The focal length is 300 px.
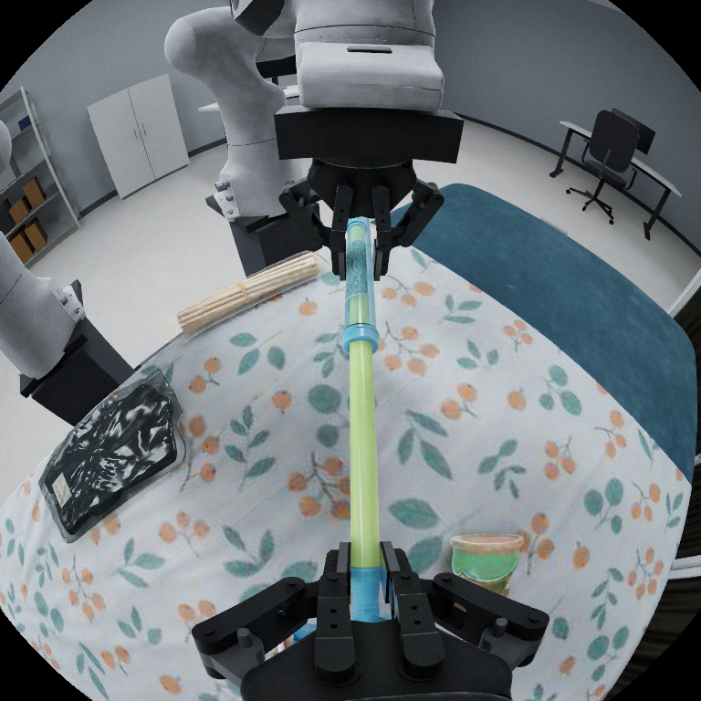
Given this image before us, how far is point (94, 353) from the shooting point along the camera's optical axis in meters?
0.39

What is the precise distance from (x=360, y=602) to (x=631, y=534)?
0.33 m

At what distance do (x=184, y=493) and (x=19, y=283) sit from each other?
0.39 metres

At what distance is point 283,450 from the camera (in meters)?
0.27

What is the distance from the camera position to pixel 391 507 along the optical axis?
0.24 meters

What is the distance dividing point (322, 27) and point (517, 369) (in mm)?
367

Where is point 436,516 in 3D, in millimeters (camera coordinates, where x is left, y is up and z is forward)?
(-77, -148, 233)

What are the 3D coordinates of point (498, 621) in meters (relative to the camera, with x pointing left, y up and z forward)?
(-0.054, -0.098, 0.068)

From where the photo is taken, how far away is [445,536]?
0.22 metres

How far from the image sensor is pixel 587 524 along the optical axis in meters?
0.21

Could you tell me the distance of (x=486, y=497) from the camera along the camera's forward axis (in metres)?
0.24

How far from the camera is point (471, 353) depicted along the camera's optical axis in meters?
0.33

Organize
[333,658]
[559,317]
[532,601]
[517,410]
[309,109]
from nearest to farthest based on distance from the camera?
1. [333,658]
2. [309,109]
3. [532,601]
4. [517,410]
5. [559,317]

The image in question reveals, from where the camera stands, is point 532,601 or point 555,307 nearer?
point 532,601

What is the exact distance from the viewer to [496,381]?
311 mm

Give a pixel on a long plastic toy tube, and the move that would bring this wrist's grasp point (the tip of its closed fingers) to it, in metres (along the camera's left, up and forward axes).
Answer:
(364, 575), offset (0.001, -0.006, -0.008)

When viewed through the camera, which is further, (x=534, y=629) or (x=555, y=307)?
(x=555, y=307)

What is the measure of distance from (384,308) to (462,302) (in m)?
0.11
